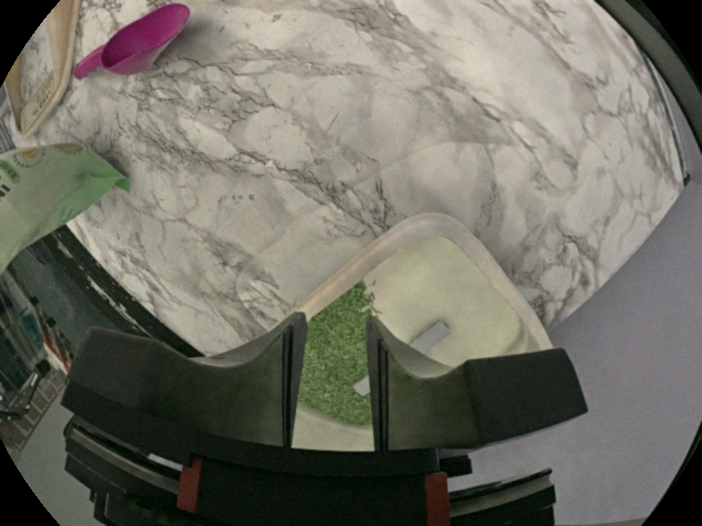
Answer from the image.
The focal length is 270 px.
(1) I'd like the distance from the camera to the grey bag clip at (430, 332). I need it in meters. Leave out the unit.
Solution: 0.280
(2) Can you tell me which is farther away, pixel (187, 230) or the purple scoop at (166, 23)?
Solution: pixel (187, 230)
(3) What's the range from the camera to pixel (228, 173)? I need it in meters. Leave out the unit.
Solution: 0.226
(4) Along the viewing direction, how far away is pixel (356, 164)? I need it in meters. Leave out the unit.
Solution: 0.214
(5) What distance is there between pixel (228, 173) and the grey bag clip at (430, 332)? I need it in meters. Leave out the unit.
Solution: 0.263
(6) Which is the more faraway one, pixel (380, 99) or pixel (245, 409)?
Solution: pixel (380, 99)
